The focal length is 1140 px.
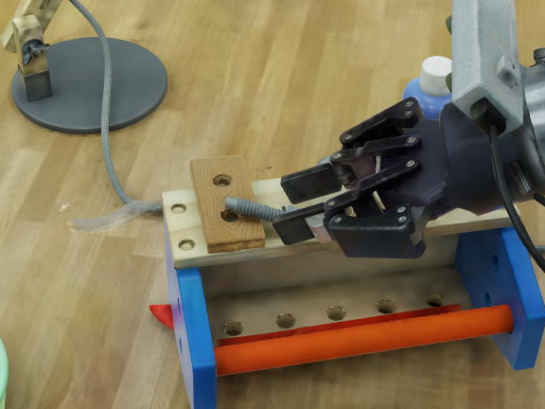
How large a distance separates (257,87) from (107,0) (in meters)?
0.222

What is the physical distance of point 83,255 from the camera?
937 millimetres

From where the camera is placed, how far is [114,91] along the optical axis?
1088 millimetres

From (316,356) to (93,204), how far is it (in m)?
0.292

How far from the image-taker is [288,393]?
0.836 m

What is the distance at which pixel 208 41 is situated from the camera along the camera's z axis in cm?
116.8

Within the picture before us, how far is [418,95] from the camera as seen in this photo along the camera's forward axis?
0.872m

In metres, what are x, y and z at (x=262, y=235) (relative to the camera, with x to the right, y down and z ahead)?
(-0.007, 0.021, 0.770)

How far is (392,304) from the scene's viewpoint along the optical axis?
89.0 centimetres

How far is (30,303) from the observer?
0.897m

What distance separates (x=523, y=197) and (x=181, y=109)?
464mm

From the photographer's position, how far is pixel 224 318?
87.4 centimetres

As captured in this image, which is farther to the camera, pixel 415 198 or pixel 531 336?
pixel 531 336

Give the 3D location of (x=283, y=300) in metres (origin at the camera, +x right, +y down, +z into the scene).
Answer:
(0.009, 0.075, 0.889)

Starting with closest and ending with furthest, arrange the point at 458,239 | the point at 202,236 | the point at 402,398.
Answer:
the point at 202,236
the point at 402,398
the point at 458,239

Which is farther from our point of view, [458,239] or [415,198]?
[458,239]

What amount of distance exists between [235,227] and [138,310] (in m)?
0.158
